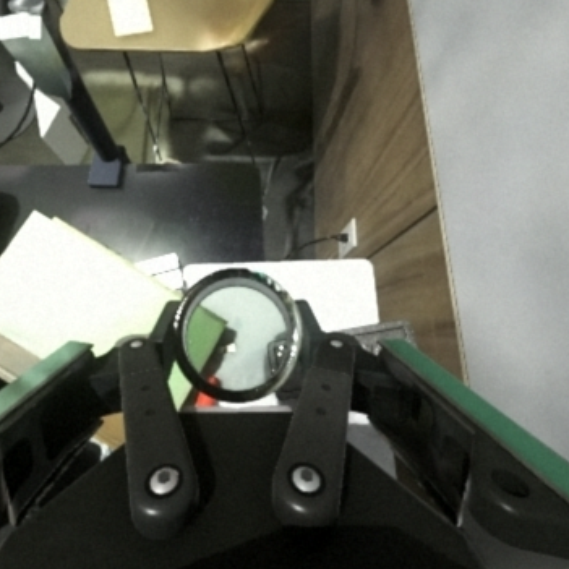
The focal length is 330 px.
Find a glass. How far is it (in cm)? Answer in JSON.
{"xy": [247, 346], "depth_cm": 19.1}
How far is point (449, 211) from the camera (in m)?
0.49
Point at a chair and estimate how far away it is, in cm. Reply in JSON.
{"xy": [222, 7], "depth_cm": 81.5}
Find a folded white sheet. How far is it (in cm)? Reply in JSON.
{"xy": [68, 136], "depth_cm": 141.8}
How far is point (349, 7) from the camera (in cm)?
109.2
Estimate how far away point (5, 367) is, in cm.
29.7
